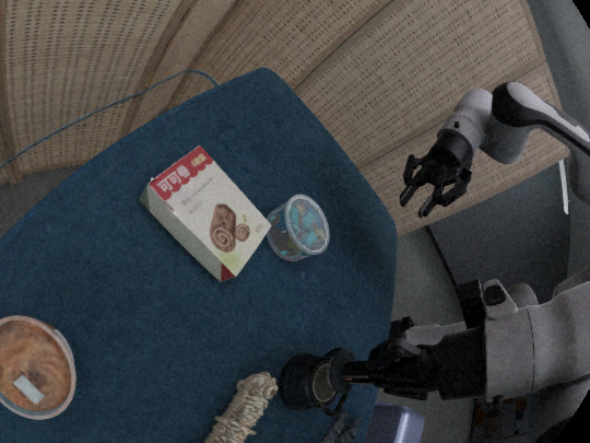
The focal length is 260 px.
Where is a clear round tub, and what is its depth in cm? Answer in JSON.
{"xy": [283, 239], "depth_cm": 38.6}
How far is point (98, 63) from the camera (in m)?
0.496
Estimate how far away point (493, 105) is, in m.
0.303
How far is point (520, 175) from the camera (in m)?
0.816
